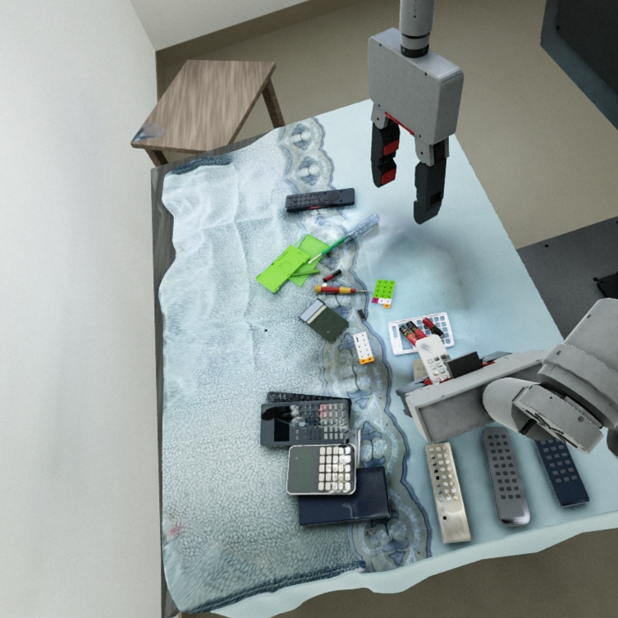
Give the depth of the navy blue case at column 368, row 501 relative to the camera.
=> approximately 0.848 m
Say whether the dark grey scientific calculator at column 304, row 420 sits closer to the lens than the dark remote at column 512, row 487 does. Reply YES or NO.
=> NO
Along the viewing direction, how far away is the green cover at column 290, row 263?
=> approximately 1.148 m
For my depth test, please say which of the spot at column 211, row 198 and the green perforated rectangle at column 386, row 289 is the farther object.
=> the spot at column 211, row 198
